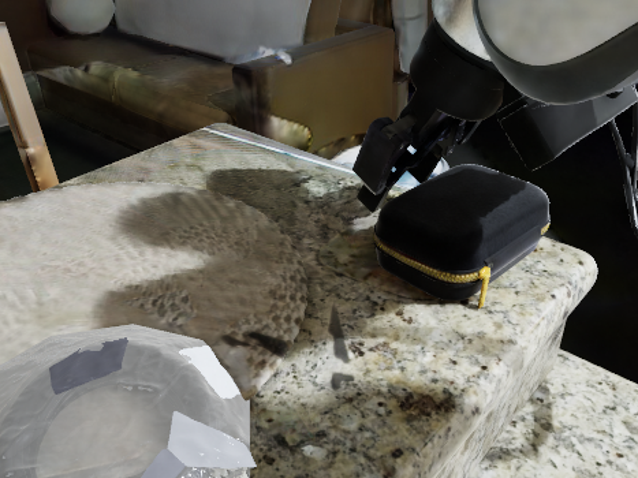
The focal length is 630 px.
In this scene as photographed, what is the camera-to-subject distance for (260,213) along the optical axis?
591 millimetres

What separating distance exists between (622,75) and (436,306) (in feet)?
0.844

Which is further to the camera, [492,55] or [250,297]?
[250,297]

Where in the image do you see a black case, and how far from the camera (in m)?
(440, 249), 0.454 m

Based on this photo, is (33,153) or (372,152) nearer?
(372,152)

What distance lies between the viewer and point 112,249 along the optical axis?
0.545 meters

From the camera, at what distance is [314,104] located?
8.215ft

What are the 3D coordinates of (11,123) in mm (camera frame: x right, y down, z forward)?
(-444, -167, 917)

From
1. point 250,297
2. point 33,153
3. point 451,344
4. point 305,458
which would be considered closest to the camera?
point 305,458

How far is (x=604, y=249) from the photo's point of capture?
225.9 centimetres

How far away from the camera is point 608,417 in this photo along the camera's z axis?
0.529m

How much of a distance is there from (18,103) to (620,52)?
86.5 centimetres

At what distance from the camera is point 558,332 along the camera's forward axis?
1.791 ft

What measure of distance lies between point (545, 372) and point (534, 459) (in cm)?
9.4

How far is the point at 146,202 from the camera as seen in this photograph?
61.4cm

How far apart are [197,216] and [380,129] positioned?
0.218 metres

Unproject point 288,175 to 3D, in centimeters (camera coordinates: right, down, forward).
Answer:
(-3.2, -6.8, 66.9)

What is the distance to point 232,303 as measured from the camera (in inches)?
18.81
